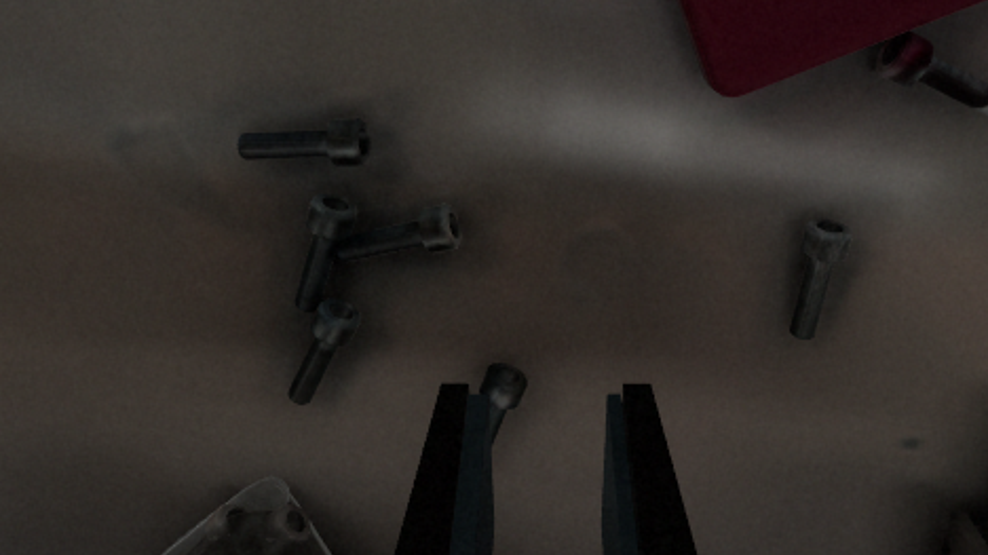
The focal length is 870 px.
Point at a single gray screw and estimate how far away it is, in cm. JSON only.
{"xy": [826, 235], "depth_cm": 17.7}
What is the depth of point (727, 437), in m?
0.203
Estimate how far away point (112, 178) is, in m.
0.186
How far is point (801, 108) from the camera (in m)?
0.178
